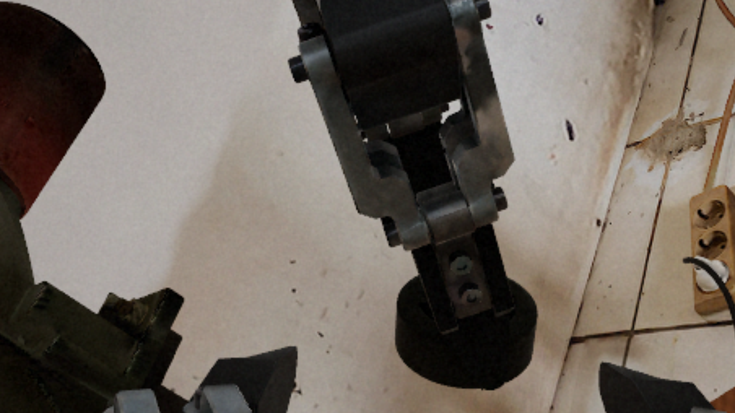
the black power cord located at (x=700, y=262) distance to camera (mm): 992
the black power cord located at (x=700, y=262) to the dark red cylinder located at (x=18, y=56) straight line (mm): 750
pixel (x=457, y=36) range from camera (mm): 189
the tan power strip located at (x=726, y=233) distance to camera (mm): 1076
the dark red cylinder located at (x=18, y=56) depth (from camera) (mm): 471
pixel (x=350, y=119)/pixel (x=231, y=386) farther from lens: pixel (x=350, y=119)
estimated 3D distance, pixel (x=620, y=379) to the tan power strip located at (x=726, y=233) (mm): 945
